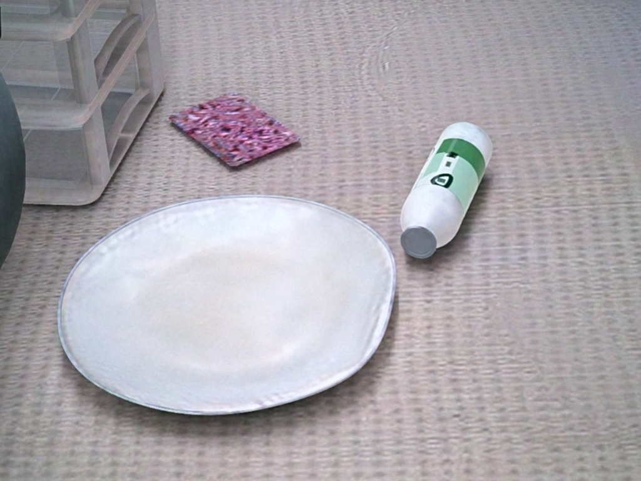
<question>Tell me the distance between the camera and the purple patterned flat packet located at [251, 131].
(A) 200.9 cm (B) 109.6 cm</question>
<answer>(B)</answer>
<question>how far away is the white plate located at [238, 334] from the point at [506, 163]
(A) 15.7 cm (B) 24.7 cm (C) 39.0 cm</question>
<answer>(B)</answer>
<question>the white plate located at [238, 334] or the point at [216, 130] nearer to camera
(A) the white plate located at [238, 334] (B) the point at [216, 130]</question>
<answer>(A)</answer>
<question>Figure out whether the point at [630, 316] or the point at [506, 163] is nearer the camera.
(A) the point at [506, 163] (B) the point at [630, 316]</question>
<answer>(B)</answer>
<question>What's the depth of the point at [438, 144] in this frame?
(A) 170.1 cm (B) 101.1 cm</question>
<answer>(B)</answer>
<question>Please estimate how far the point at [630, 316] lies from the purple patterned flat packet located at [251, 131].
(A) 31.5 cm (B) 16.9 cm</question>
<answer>(A)</answer>
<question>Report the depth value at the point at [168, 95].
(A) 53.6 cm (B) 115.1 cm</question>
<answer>(B)</answer>
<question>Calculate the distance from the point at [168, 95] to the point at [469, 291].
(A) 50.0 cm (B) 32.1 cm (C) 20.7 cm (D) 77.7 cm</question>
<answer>(B)</answer>
